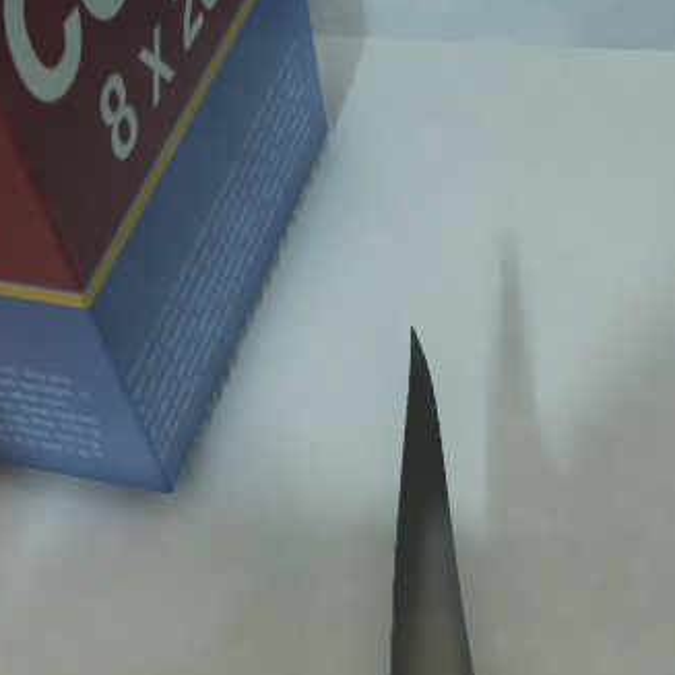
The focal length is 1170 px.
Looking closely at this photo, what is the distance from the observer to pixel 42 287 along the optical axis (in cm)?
19.3

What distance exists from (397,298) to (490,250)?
0.026 metres

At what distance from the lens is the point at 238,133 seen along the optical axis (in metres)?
0.243

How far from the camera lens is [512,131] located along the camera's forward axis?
0.298 m

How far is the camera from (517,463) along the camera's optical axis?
237mm

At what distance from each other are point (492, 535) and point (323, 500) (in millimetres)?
35

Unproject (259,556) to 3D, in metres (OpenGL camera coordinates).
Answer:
(-0.015, -0.043, -0.231)

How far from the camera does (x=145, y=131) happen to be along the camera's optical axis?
0.203 meters

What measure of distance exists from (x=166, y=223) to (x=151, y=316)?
1.7 centimetres

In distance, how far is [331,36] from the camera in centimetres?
32.9

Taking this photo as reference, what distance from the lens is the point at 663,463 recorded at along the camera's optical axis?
0.764ft

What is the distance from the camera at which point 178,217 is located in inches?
8.71

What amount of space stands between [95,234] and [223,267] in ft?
0.186

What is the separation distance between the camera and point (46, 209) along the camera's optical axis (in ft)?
0.581

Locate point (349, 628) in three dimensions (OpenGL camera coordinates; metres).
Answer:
(0.003, -0.054, -0.219)

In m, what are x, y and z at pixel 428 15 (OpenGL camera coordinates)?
(0.025, 0.087, -0.317)
